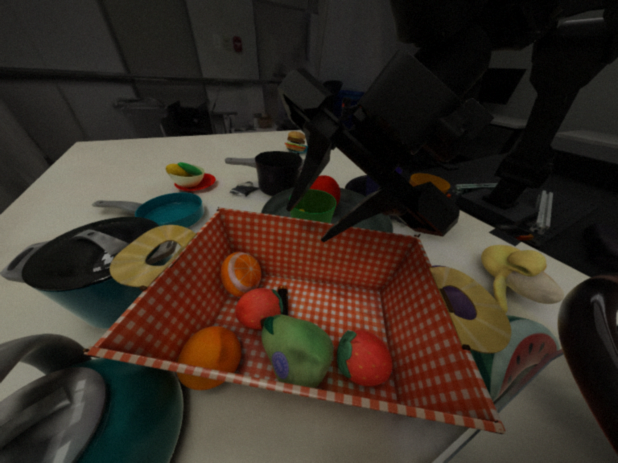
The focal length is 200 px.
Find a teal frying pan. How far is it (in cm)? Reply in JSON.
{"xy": [180, 214], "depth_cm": 41.1}
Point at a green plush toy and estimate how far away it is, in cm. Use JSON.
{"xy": [292, 353], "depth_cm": 17.2}
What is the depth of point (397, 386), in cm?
19.5
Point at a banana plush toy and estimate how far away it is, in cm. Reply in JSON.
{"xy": [533, 286], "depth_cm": 26.5}
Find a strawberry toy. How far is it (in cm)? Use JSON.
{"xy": [368, 366], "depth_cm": 17.6}
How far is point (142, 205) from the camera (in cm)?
38.6
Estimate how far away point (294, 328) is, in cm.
18.7
